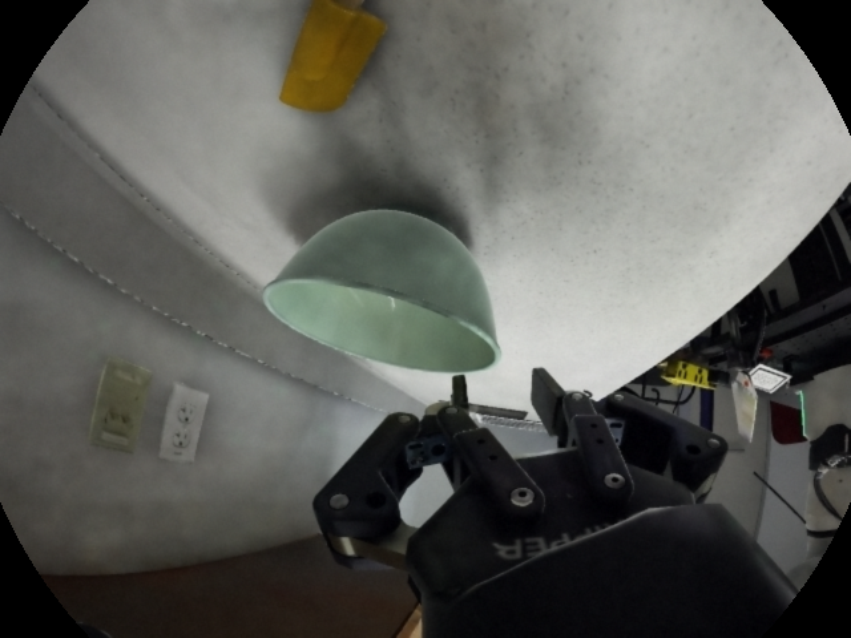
How far is the green bowl at <398, 301> from me, looking through this camera?
A: 468 mm B: 292 mm
Answer: B
how to center the jaws on the green bowl at <398, 301>? left or right, up or down, how much
A: 65 mm left and 24 mm up B: 65 mm right and 24 mm up C: 65 mm right and 24 mm down D: 65 mm left and 24 mm down
Answer: A
Lateral offset, tool tip to the point at <218, 247>?
A: 302 mm left B: 302 mm right
Answer: A
Say how the jaws should travel, in their own frame, to arrive at the point at <551, 250>.
A: 54 mm right, 73 mm up and 71 mm forward B: 54 mm right, 73 mm down and 71 mm forward C: 54 mm left, 73 mm down and 71 mm forward D: 54 mm left, 73 mm up and 71 mm forward
Answer: A
Is the point at <92, 378> right of the gripper or left of it?
A: left B: right
Answer: A
in my own camera frame should I move up or down so I'm pointing straight at the point at <218, 247>
A: down B: up
Answer: B
How far vertically does the point at <92, 378> sit from the gripper's forward line, in the gripper's own frame?
A: 42 mm up B: 42 mm down
Answer: B
